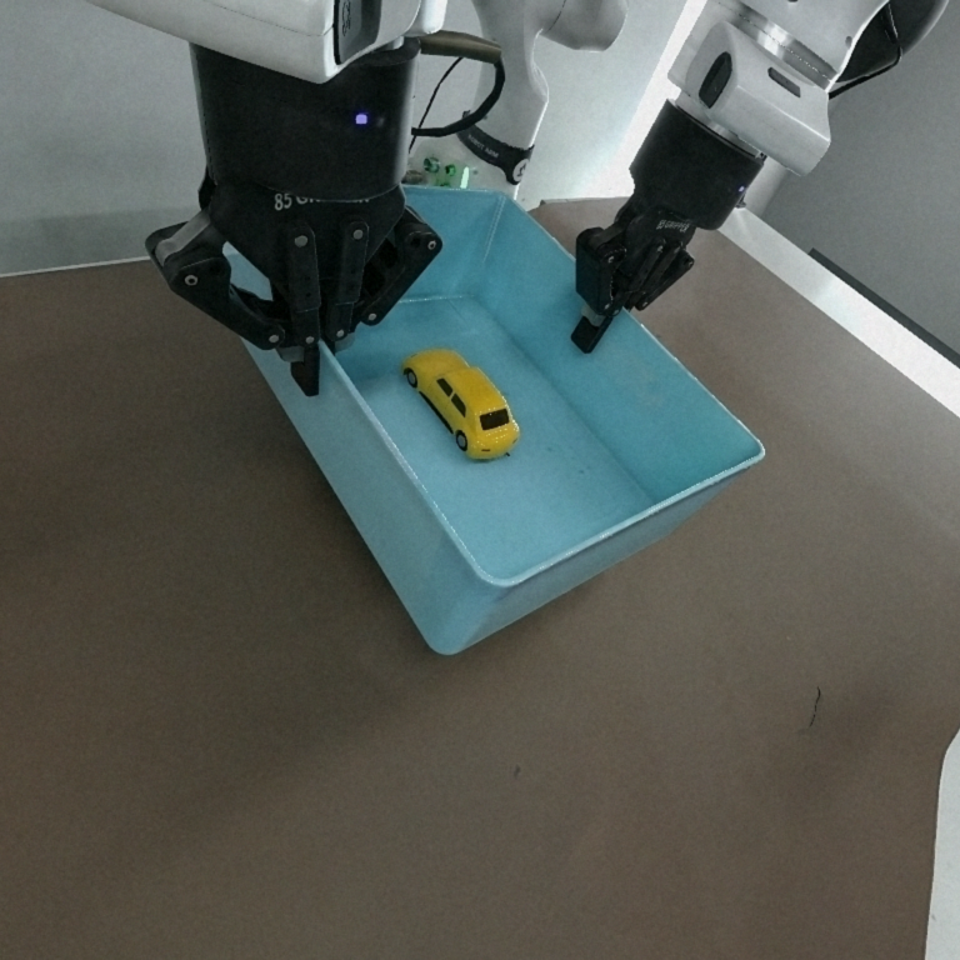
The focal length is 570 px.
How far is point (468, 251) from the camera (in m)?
0.516
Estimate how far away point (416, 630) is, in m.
0.381
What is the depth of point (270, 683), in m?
0.326
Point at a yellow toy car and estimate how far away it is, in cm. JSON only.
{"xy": [469, 419], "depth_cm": 40.5}
